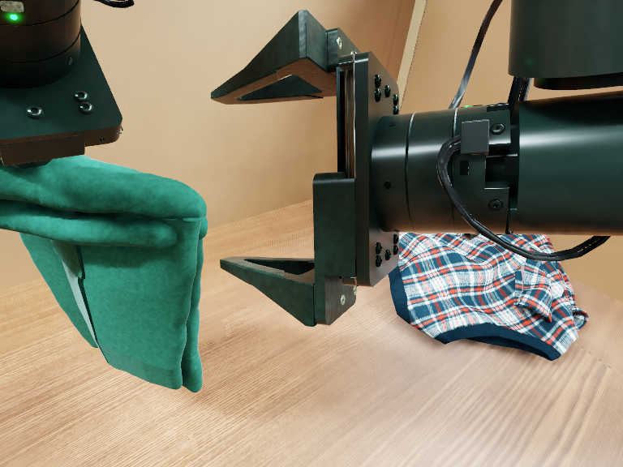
lens-to-green cloth seen at (127, 276) distance	29.4 centimetres.
dist the spot at pixel (180, 385) to the green cloth seen at (127, 276)	12.4 centimetres.
farther object (the spot at pixel (514, 378) | the spot at pixel (603, 282))	The spot at pixel (603, 282).
